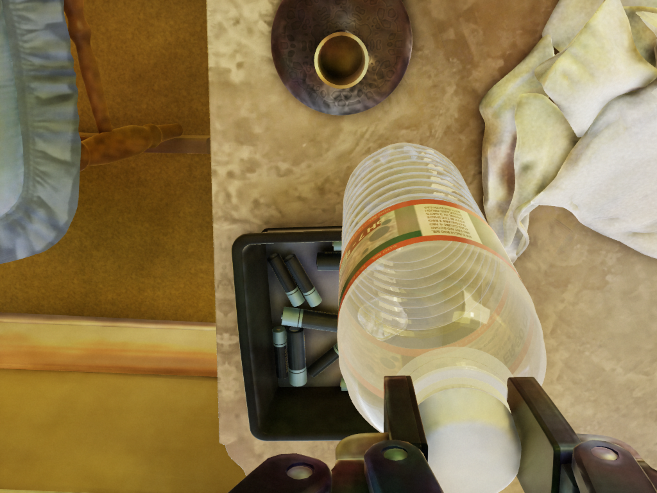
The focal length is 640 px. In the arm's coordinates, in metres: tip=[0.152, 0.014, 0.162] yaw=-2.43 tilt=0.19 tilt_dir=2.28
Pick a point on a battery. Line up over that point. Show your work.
Battery: pixel (277, 259)
Going straight down, the gripper lands at: (418, 267)
Offset right in the image: about -0.077 m
Offset up in the image: about -0.087 m
Image right, in the arm's axes = (cos(yaw), sin(yaw)) = (cos(-2.43), sin(-2.43)) = (-0.757, -0.653)
Image up, in the arm's axes = (-sin(yaw), cos(yaw)) = (0.653, -0.757)
Move = offset right * image right + offset up * image up = -0.077 * (-0.757, -0.653) + (-0.087) * (0.653, -0.757) = (0.001, 0.116) m
New position = tip + move = (0.152, 0.014) + (0.001, 0.116) = (0.153, 0.130) m
Distance to move = sqrt(0.001^2 + 0.116^2) = 0.116 m
Lined up before moving (within 0.02 m)? 0.116 >= 0.02, so no
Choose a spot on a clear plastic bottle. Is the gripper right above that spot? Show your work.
Clear plastic bottle: pixel (401, 205)
Going straight down, the gripper lands at: (418, 267)
Offset right in the image: about -0.009 m
Offset up in the image: about 0.030 m
Image right, in the arm's axes = (cos(yaw), sin(yaw)) = (cos(-2.43), sin(-2.43)) = (-0.757, -0.653)
Image up, in the arm's axes = (-sin(yaw), cos(yaw)) = (0.653, -0.757)
Move = offset right * image right + offset up * image up = -0.009 * (-0.757, -0.653) + 0.030 * (0.653, -0.757) = (0.026, -0.017) m
New position = tip + move = (0.152, 0.014) + (0.026, -0.017) = (0.178, -0.003) m
Distance to move = sqrt(0.026^2 + (-0.017)^2) = 0.031 m
Lined up (within 0.02 m)? 0.031 >= 0.02, so no
